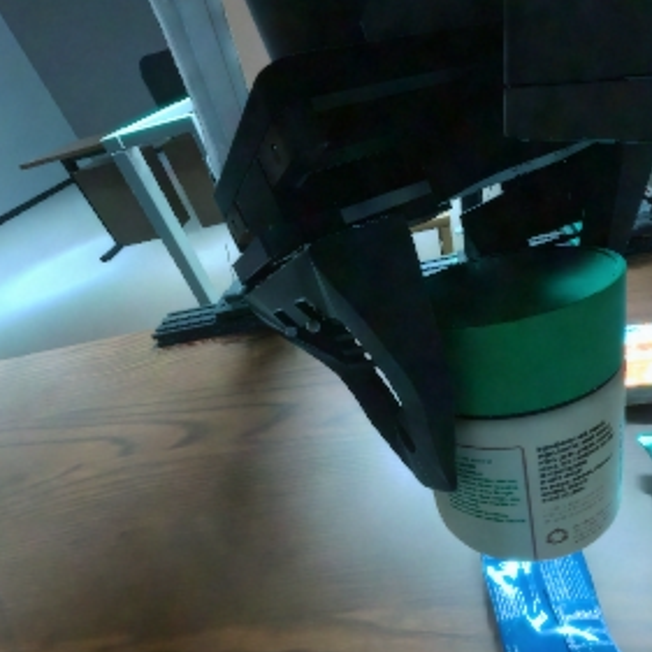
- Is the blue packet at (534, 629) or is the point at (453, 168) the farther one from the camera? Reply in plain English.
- The blue packet at (534, 629).
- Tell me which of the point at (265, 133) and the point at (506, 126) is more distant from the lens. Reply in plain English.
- The point at (265, 133).
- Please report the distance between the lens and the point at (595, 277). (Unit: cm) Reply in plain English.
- I'd say 10.2 cm.
